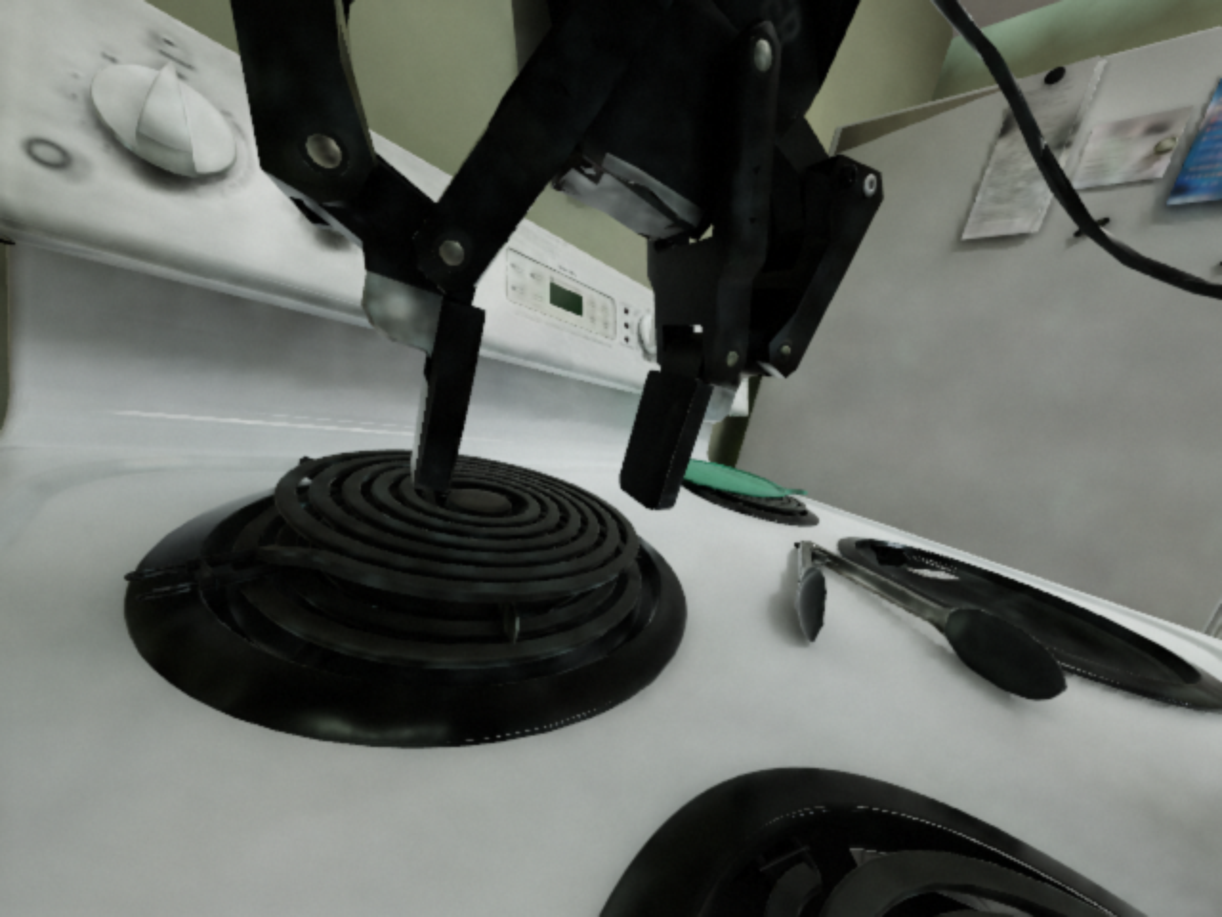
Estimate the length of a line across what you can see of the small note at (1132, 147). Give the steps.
True size ≈ 9.6 cm
Endpoints: (1126, 118), (1139, 181)
Size in the image = sqrt((1139 - 1126)^2 + (181 - 118)^2) = 64 px
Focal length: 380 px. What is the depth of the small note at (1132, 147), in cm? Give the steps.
Distance = focal length * true size / size in the image = 380 * 9.6 / 64 = 57.0 cm
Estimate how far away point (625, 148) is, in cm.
7.4
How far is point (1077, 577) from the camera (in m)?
0.571
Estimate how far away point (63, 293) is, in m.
0.212
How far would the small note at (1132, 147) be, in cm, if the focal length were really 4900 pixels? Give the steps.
Distance = focal length * true size / size in the image = 4900 * 9.6 / 64 = 735.0 cm
